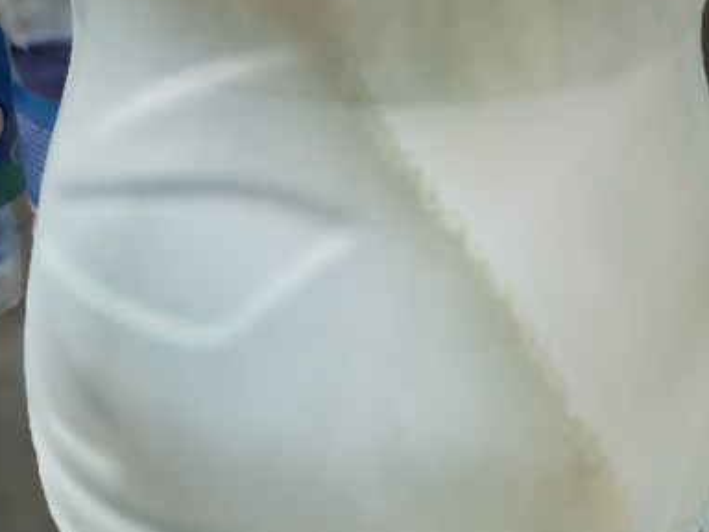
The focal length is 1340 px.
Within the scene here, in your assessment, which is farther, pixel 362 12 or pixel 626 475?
pixel 626 475

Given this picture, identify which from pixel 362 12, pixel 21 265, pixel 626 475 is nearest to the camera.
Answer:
pixel 362 12

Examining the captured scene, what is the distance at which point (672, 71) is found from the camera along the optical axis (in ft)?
0.379

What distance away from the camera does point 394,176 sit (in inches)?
4.18

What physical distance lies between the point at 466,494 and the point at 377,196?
2.7cm

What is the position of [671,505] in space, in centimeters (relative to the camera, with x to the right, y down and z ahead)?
(3.0, 2.2, 12.5)

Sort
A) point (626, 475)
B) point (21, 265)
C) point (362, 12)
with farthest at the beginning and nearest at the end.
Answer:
point (21, 265) > point (626, 475) > point (362, 12)

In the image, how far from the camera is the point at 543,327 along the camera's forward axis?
11.1 cm

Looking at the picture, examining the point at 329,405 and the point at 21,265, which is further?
the point at 21,265

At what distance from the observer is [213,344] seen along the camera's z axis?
113mm

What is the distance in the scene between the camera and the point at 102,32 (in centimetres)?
11.4

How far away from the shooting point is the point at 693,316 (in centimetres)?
12.1

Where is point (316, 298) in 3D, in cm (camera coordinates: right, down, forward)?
(-0.3, 0.3, 10.9)

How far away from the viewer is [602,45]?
0.106 metres

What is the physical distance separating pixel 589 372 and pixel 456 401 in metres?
0.012

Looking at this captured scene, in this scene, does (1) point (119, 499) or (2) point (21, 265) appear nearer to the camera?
(1) point (119, 499)

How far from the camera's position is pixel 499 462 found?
11.3 cm

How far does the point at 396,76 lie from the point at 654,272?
0.101 feet

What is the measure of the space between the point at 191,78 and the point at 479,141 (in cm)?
2.4

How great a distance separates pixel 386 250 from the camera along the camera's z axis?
0.107 m

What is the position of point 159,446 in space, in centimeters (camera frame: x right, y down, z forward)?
(-1.7, 1.6, 11.8)

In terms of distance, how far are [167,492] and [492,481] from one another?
0.029m

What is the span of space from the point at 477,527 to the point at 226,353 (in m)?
0.026
